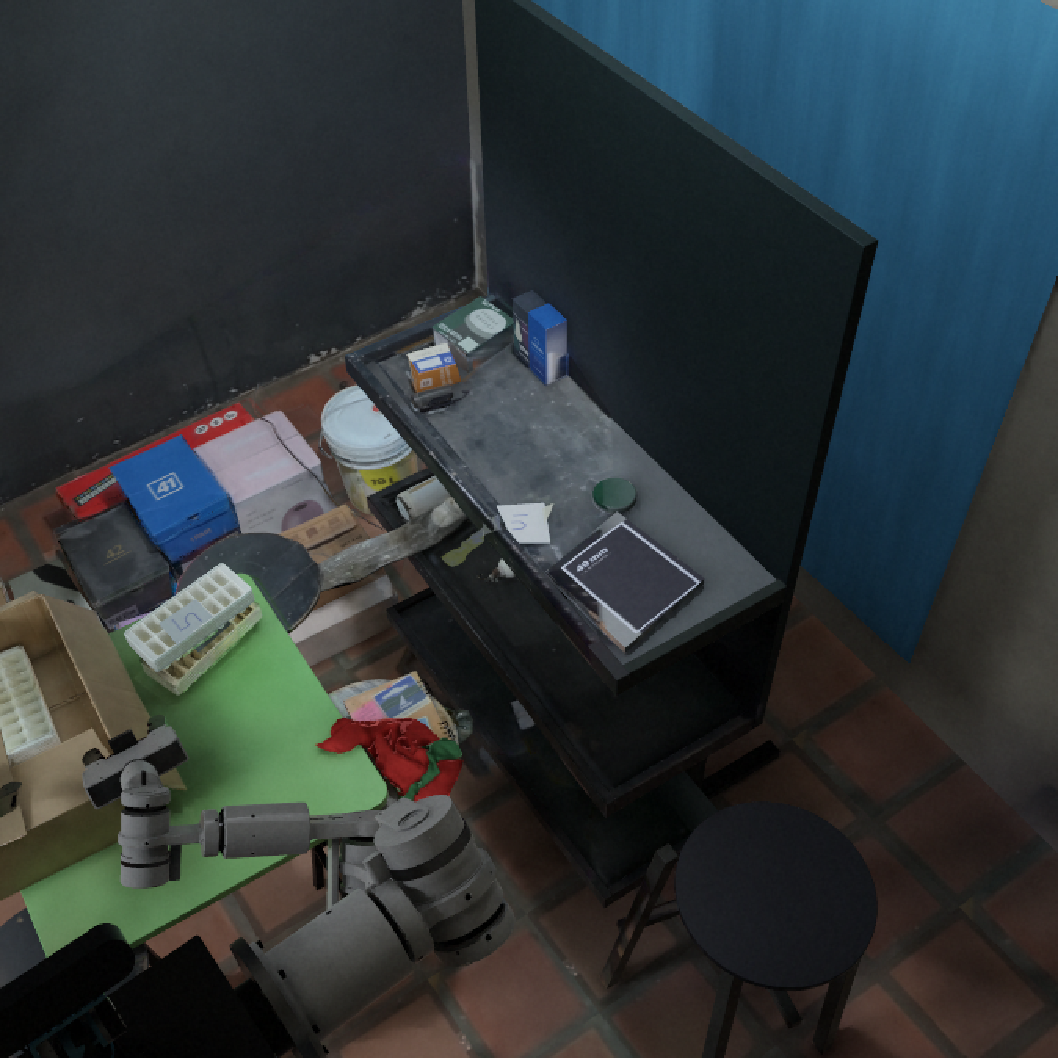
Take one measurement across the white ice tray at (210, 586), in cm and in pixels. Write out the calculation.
Actual span ≈ 9.3 cm
Edges: (200, 603), (237, 575)
Apparent span = sqrt((237 - 200)^2 + (603 - 575)^2) = 46 px
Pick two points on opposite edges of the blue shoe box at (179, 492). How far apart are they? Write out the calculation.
Actual span ≈ 22.5 cm
Edges: (139, 517), (212, 473)
Apparent span = sqrt((212 - 139)^2 + (517 - 473)^2) = 85 px
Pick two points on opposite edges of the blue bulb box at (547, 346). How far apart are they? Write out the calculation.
Actual span ≈ 15.4 cm
Edges: (547, 304), (547, 382)
Apparent span = 382 - 304 = 78 px
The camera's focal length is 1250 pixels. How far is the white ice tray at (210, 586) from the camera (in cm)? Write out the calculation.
Distance = focal length * actual span / apparent span = 1250 * 9.3 / 46 = 252.7 cm
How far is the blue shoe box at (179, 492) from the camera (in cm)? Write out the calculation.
Distance = focal length * actual span / apparent span = 1250 * 22.5 / 85 = 330.9 cm
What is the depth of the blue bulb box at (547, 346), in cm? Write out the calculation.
Distance = focal length * actual span / apparent span = 1250 * 15.4 / 78 = 246.8 cm
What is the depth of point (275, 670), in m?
2.50
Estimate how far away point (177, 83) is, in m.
3.25
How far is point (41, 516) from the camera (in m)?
3.76
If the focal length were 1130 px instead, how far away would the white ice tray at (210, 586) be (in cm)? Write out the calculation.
Distance = focal length * actual span / apparent span = 1130 * 9.3 / 46 = 228.5 cm
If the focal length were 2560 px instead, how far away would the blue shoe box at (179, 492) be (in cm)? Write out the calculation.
Distance = focal length * actual span / apparent span = 2560 * 22.5 / 85 = 677.6 cm
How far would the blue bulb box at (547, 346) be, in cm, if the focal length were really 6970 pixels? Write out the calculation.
Distance = focal length * actual span / apparent span = 6970 * 15.4 / 78 = 1376.1 cm
